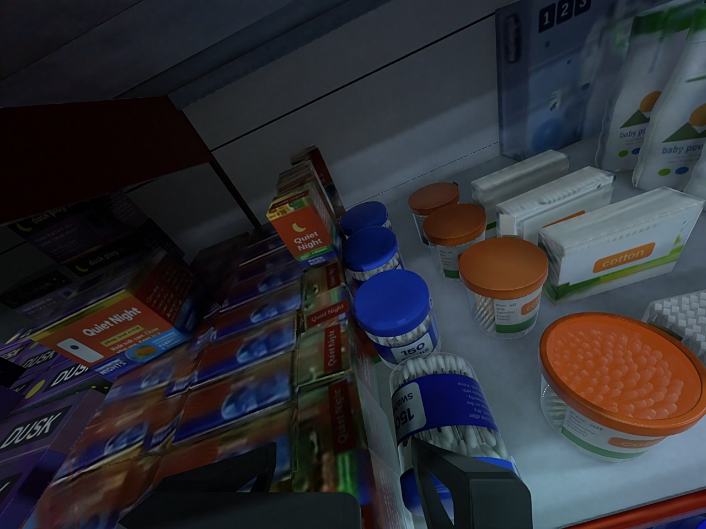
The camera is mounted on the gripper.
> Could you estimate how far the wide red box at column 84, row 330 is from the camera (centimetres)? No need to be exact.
About 26 cm.
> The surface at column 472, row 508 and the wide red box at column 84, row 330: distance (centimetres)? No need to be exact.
Straight line: 35 cm.
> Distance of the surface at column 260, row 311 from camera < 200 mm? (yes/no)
No.
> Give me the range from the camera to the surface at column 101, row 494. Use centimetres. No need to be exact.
The depth is 19 cm.
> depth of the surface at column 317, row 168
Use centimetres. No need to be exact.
Its depth is about 42 cm.
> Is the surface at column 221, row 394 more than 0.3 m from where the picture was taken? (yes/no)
No.
